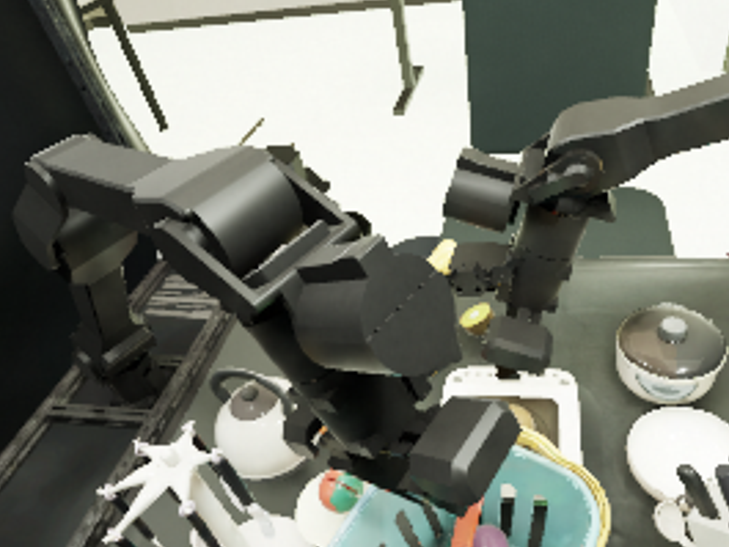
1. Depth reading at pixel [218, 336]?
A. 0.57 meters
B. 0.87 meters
B.
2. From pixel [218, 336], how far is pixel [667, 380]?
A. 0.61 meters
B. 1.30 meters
A.
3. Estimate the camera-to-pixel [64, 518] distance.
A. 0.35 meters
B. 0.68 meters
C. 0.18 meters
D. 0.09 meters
B.
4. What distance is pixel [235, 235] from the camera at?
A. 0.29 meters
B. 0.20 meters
A.
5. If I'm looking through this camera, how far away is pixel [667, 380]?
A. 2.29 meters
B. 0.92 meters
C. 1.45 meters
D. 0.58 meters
D.
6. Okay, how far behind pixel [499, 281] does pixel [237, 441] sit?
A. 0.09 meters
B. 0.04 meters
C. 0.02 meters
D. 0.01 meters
A.
